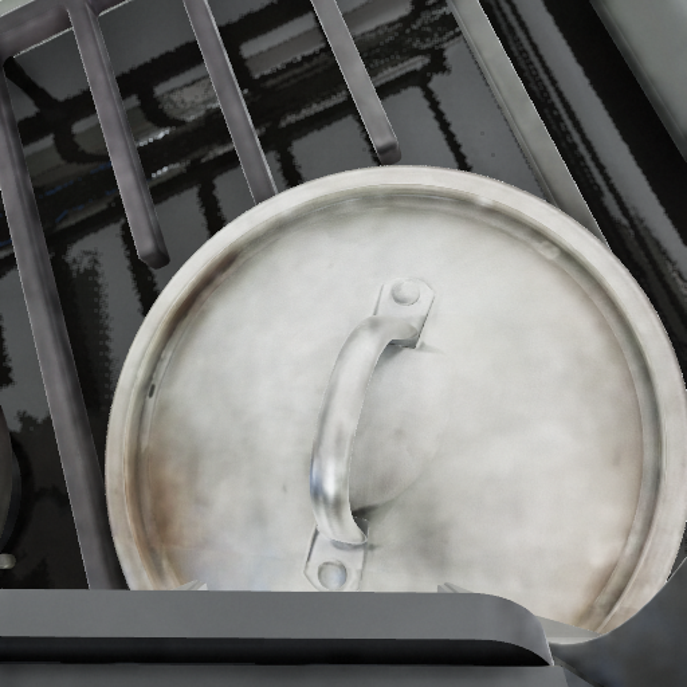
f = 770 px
Query: What lateral correction lines the TCP up with the spot at (507,65)?
Result: right by 6.9 centimeters
Query: What's the straight-line gap from fingertip to the spot at (150,50)?
Result: approximately 31.3 centimeters
Query: Tell me the horizontal and vertical moves to align the end effector with the spot at (321,269).
Result: left by 0.1 centimeters and up by 0.7 centimeters
Query: Would the gripper still be short of the spot at (321,269) after advancing 30 centimeters in the direction it points? (yes/no)
Result: no
Query: Approach-axis distance from fingertips to the spot at (507,65), please.
Result: approximately 19.2 centimeters
